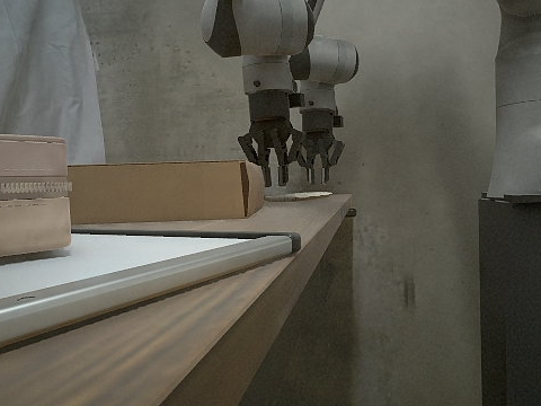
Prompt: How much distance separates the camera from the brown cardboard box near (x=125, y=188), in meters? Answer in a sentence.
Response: In this image, the depth of the brown cardboard box near (x=125, y=188) is roughly 0.50 metres.

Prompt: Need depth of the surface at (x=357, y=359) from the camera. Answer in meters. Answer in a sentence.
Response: From where the picture was taken, the surface at (x=357, y=359) is about 1.26 metres away.

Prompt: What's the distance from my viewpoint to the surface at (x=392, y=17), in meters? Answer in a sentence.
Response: The distance from the camera to the surface at (x=392, y=17) is 1.20 metres.

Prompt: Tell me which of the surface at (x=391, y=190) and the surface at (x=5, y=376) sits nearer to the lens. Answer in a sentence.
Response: Measured from the camera, the closer of the surface at (x=391, y=190) and the surface at (x=5, y=376) is the surface at (x=5, y=376).

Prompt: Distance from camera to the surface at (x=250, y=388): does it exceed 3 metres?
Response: no

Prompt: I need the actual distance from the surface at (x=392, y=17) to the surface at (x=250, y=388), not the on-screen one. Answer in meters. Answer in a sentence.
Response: The estimated distance from the surface at (x=250, y=388) to the surface at (x=392, y=17) is 1.12 metres.

